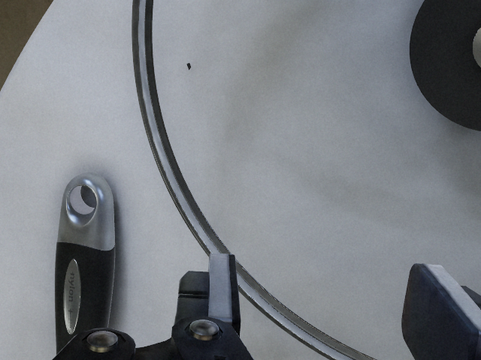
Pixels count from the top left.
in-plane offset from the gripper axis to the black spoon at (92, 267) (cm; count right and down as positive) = -8.4, +5.2
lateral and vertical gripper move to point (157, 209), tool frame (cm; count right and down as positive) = -5.3, +2.7
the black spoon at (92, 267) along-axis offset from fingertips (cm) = 12.3
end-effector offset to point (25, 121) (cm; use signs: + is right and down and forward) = -12.1, -1.1, +15.8
